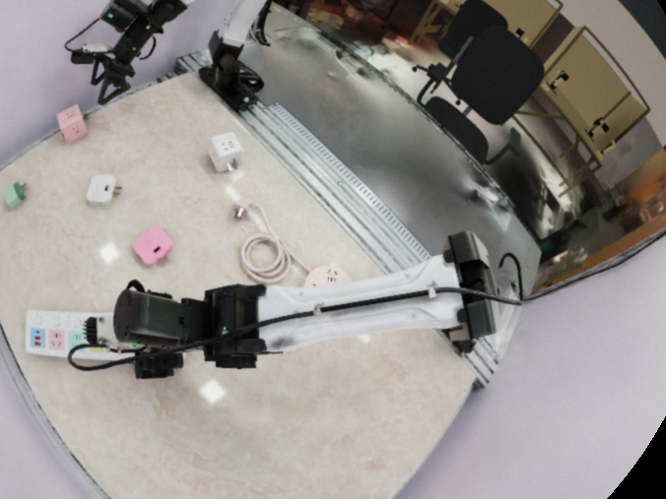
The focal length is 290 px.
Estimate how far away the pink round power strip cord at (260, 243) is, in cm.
54.5
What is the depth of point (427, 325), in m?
0.209
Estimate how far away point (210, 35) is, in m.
0.764
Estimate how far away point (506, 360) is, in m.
0.524
